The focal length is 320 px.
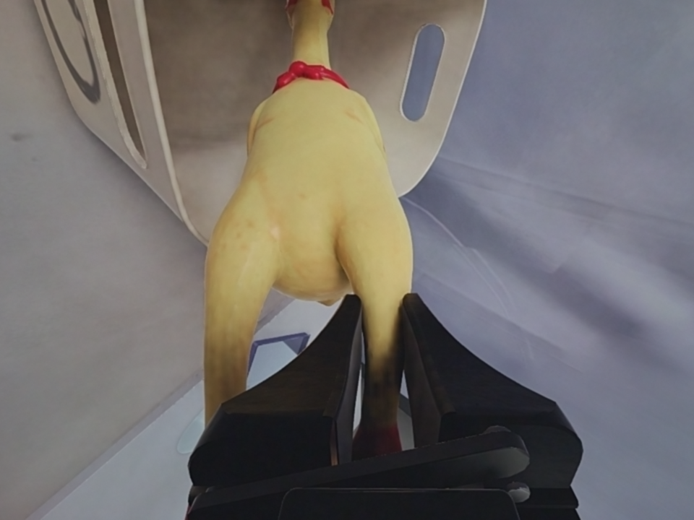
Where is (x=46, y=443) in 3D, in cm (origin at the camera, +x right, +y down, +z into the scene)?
(-27.7, 17.1, 32.7)

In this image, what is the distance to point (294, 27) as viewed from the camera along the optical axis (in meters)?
0.217

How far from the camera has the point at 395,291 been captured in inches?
4.53

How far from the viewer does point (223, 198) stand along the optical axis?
0.226 meters

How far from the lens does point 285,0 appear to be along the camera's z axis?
271mm

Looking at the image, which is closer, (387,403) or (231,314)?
(387,403)

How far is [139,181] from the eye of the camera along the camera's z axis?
266 mm

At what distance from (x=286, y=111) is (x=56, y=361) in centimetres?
29.6

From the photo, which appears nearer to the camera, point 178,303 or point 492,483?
point 492,483

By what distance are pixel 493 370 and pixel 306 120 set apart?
13.2 centimetres

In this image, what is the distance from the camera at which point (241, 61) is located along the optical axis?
27.1cm

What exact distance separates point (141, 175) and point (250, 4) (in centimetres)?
17.8

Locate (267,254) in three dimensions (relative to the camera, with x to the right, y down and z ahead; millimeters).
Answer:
(-31, -2, 133)

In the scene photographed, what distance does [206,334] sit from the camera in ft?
0.393

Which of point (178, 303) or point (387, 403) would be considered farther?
point (178, 303)

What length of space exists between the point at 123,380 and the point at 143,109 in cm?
33.3

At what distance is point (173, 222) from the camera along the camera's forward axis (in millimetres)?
305

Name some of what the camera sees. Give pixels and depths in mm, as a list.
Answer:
- yellow rubber chicken (277,222): 136 mm
